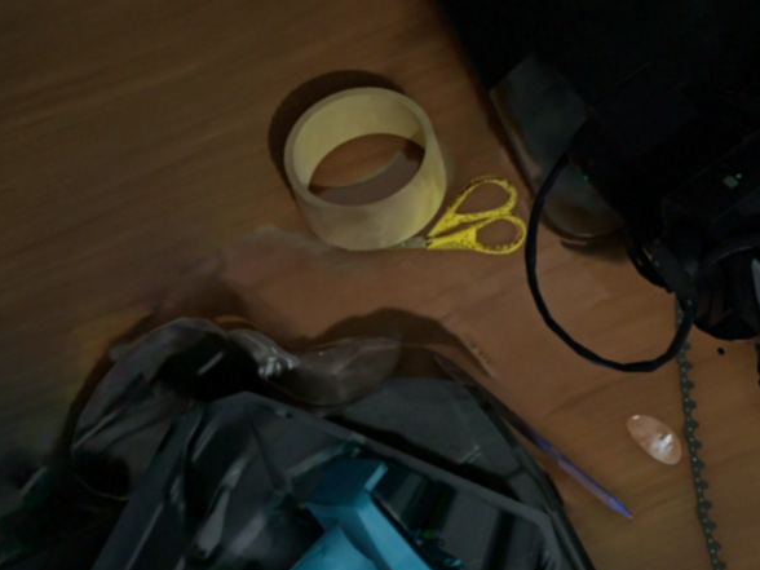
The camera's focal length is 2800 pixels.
Query: Not the length, the width: how wide is the yellow tape roll located at (x=332, y=222), in centimetres? Tell me briefly.
Result: I'd estimate 9 cm.
Query: Quick one: depth of the yellow scissors located at (x=447, y=219), in centimetres? Tell me briefly.
Result: I'd estimate 163 cm.
Query: what is distance of the pen located at (x=504, y=410) to the camera
I need it in centimetres. Tell me briefly.
Result: It's 156 cm away.
